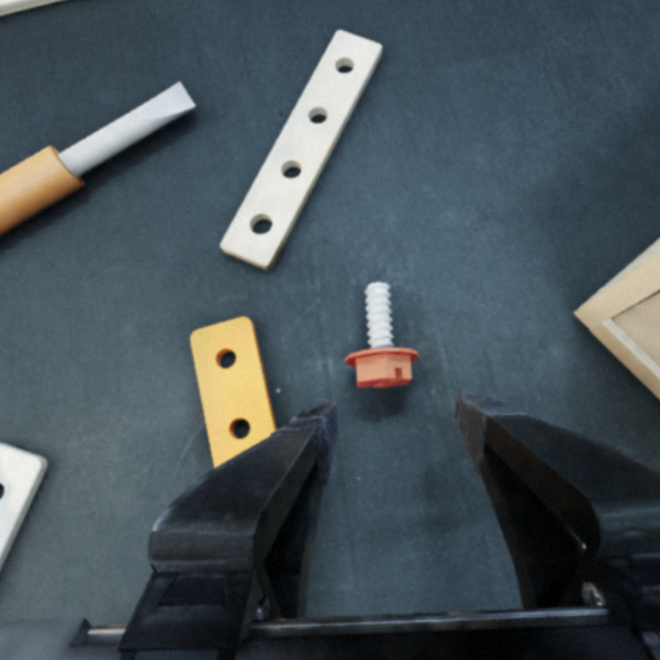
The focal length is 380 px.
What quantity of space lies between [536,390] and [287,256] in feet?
0.478

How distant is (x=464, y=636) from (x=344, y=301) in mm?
163

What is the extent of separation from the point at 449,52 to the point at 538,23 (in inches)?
2.23

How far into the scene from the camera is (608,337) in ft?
0.565

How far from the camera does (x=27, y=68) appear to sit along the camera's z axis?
0.904ft

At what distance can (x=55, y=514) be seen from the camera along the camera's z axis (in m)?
0.187

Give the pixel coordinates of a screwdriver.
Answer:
(46, 175)

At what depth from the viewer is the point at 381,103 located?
23.9 cm

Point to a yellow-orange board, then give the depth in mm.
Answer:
(232, 389), 189 mm

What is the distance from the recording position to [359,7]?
0.262 meters

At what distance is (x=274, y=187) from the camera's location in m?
0.222

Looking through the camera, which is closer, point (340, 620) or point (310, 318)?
point (340, 620)

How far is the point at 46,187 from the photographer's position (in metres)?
0.227

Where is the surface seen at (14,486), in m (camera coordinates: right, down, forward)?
(-0.147, 0.077, 0.188)

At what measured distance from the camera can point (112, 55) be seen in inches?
10.69

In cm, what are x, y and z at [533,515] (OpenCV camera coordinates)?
(5.7, 5.2, 9.5)

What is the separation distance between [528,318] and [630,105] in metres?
0.142

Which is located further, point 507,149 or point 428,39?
point 428,39

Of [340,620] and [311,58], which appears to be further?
[311,58]

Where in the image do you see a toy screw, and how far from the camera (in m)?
(388, 371), 0.158 m

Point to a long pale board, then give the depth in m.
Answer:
[305,140], 0.229 m
